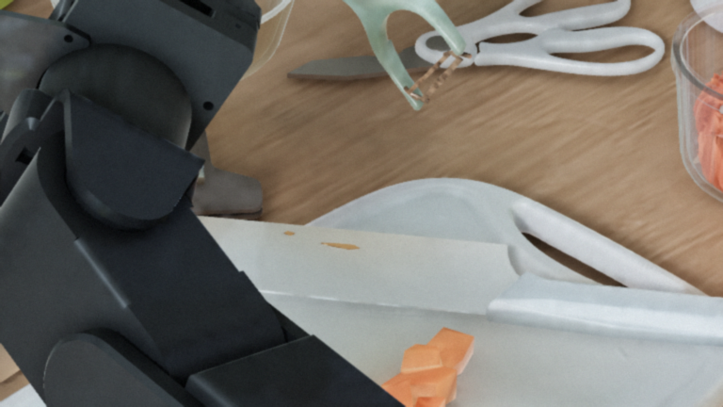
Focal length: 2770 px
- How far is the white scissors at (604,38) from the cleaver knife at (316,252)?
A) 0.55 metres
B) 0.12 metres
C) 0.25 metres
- C)
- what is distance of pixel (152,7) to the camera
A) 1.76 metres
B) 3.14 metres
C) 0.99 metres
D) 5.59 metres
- C)
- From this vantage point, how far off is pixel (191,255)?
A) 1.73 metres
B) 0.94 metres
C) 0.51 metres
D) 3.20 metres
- B)
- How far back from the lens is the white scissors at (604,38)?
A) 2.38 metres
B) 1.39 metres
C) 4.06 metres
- B)
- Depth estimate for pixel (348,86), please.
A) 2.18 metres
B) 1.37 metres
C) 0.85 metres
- B)
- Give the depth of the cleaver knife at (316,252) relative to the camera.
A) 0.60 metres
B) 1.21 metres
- B)
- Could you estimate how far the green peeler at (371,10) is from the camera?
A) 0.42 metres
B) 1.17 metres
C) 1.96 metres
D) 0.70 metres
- B)
